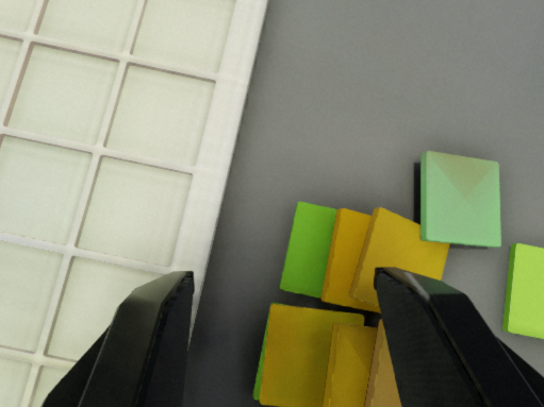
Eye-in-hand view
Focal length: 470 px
* **point 40,392 depth (from camera):** 5 in.
* **camera-to-green tile at pixel 475,215 distance:** 5 in.
* **point 472,9 camera depth:** 6 in.
* **depth of point 509,246:** 6 in.
* **true distance point 306,297 to the green tile at pixel 475,215:** 2 in.
